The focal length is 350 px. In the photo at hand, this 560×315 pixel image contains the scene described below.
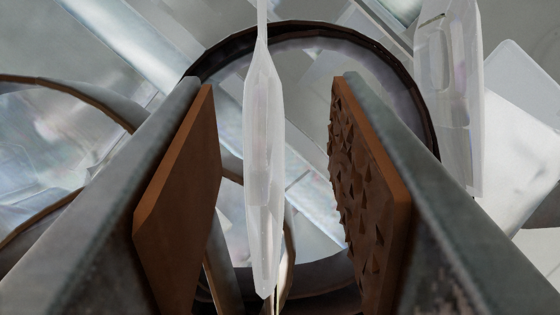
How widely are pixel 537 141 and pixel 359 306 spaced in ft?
0.434

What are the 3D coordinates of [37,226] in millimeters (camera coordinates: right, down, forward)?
(-101, 29, 147)

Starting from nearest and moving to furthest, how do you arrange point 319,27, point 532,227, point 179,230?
point 179,230 → point 319,27 → point 532,227

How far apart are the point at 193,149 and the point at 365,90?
3.5 cm

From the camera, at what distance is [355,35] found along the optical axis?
15.7 centimetres

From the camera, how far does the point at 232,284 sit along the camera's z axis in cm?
16.2

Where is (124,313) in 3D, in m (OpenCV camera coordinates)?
(-0.017, 0.017, 0.039)

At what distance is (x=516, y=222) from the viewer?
0.200 metres

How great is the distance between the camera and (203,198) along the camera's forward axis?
68 mm

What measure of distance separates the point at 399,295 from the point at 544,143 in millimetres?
199

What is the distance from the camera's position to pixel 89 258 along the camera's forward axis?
33mm

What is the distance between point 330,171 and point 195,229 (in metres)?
0.041

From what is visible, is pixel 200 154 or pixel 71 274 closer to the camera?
pixel 71 274

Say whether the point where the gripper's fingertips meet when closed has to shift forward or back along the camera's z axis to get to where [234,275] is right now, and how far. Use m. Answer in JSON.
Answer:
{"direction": "forward", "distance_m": 0.083}

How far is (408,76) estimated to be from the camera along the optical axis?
16.0 cm

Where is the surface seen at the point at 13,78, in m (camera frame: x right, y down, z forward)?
(-0.096, -0.028, 0.127)

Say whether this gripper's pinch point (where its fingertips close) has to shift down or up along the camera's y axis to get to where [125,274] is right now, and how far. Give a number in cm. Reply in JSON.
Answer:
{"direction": "down", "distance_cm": 2.1}

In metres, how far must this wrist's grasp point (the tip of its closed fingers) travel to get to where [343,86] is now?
0.021

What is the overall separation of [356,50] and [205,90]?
11.2 centimetres

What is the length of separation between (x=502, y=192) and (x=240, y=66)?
160 millimetres

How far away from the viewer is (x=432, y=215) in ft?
0.120

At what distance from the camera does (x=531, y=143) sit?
0.194m

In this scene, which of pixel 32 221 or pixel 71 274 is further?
pixel 32 221

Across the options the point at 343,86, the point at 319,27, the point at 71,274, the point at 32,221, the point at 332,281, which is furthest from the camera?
the point at 332,281

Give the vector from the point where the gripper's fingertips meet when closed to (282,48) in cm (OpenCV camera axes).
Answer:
(0.3, -4.7, 8.9)

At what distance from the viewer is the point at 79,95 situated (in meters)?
0.128

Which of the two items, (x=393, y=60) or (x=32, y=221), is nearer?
(x=32, y=221)
